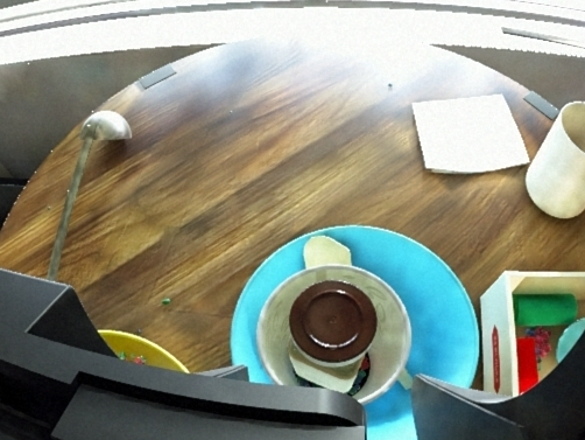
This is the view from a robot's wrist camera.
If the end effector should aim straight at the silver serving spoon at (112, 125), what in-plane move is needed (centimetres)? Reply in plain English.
25 cm to the left and 2 cm up, then it's aligned.
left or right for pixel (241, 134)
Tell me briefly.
Going by the photo, left.
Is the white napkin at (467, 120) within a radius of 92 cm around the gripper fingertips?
yes
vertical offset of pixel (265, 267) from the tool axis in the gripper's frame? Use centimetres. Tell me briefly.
Move 5 cm down.
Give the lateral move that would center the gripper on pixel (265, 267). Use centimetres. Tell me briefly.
Probably 6 cm to the left.
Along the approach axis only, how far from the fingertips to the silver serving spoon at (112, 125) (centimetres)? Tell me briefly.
It's 29 cm.
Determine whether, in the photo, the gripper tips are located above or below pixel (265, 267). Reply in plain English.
The gripper tips appear below pixel (265, 267) in the photo.
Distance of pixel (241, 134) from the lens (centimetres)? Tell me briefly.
Maybe 47 cm.
